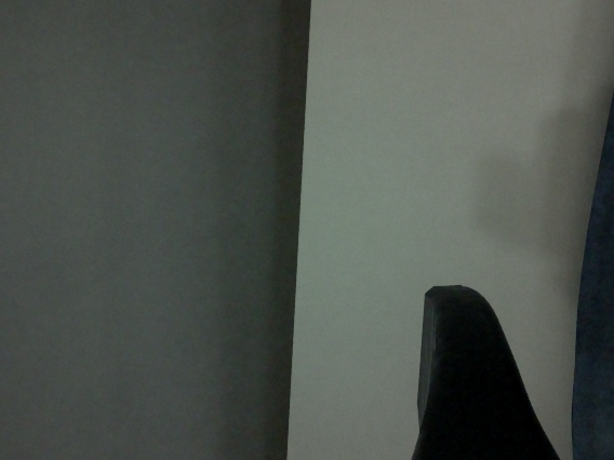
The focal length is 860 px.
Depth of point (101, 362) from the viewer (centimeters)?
26.3
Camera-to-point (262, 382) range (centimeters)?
35.4
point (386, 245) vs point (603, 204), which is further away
point (386, 245)
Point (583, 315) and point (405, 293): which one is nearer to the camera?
point (583, 315)
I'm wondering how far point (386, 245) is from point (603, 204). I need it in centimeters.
6.9
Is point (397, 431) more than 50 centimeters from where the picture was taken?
no
